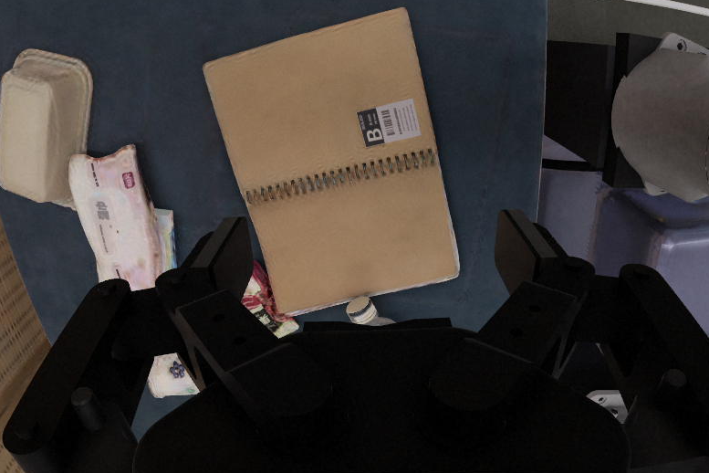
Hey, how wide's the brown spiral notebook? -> Something like 21.1 cm.
